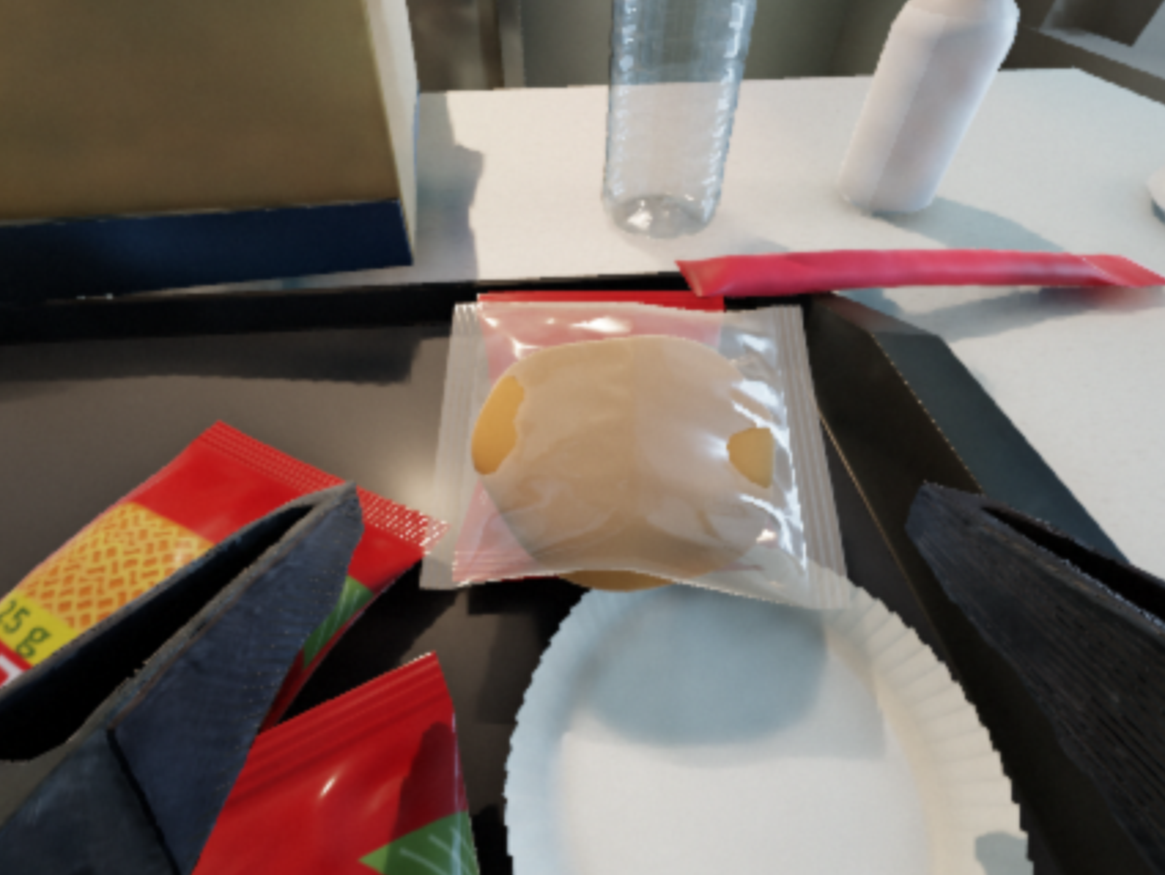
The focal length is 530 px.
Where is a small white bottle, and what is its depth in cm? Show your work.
Location: (938, 67)
Edge pixels: (888, 35), (989, 85)
Apparent span = √((989 - 888)² + (85 - 35)²) = 113 px
Physical span ≈ 5.6 cm
Depth = focal length × physical span / apparent span = 530 × 5.6 / 113 = 26.3 cm
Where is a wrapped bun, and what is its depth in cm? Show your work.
Location: (719, 442)
Edge pixels: (438, 438), (824, 457)
Apparent span = √((824 - 438)² + (457 - 438)²) = 386 px
Physical span ≈ 9.8 cm
Depth = focal length × physical span / apparent span = 530 × 9.8 / 386 = 13.5 cm
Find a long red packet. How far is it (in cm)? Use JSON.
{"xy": [977, 264], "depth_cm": 23.5}
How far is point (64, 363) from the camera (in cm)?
22.0
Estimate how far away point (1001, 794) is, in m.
0.112
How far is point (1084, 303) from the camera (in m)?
0.260
